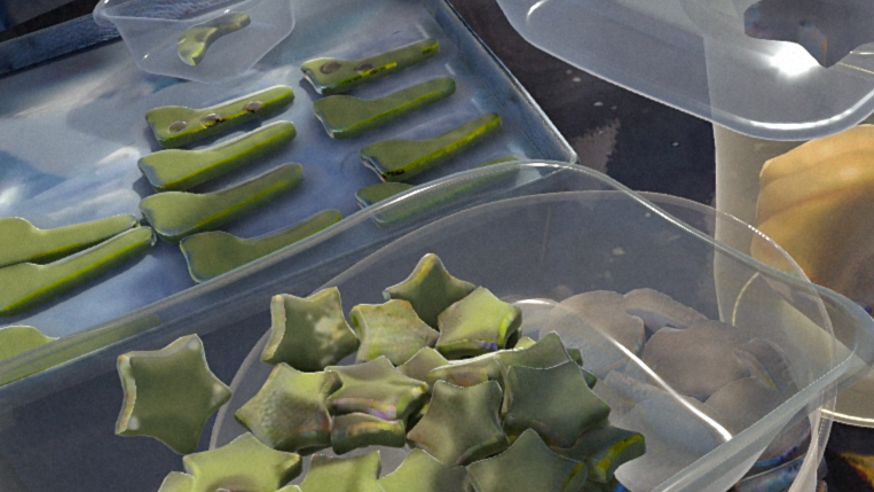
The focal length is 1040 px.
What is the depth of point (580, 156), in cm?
45.4
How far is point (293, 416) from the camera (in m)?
0.24
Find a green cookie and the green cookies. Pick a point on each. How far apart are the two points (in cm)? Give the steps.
Green cookie: at (209, 208), depth ≈ 44.7 cm
Green cookies: at (490, 381), depth ≈ 25.0 cm
Gap across the image ≈ 14.0 cm
Depth gap = 44.7 - 25.0 = 19.7 cm
Total distance = √(gap across the image² + depth gap²) = √(14.0² + 19.7²) = 24.2 cm
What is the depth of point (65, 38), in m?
0.60
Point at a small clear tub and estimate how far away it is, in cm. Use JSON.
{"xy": [212, 31], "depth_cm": 52.7}
